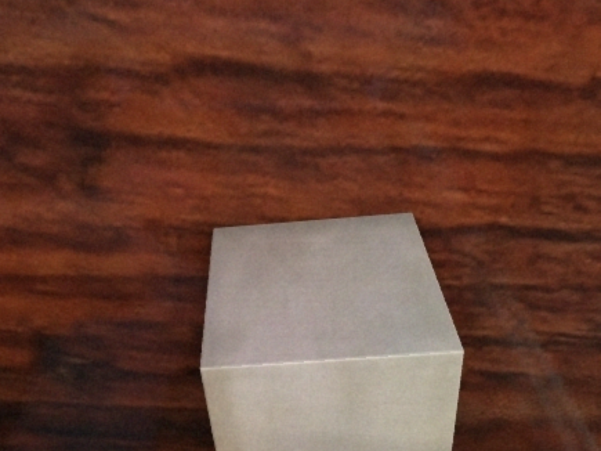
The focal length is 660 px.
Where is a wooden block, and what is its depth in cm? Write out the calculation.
Location: (318, 343)
Edges: (201, 376), (462, 363)
Apparent size = sqrt((462 - 201)^2 + (376 - 363)^2) = 261 px
Physical size ≈ 5.7 cm
Distance from the camera = focal length * physical size / apparent size = 660 * 5.7 / 261 = 14.4 cm
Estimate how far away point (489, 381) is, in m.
0.23
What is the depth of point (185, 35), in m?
0.16
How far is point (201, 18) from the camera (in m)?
0.16
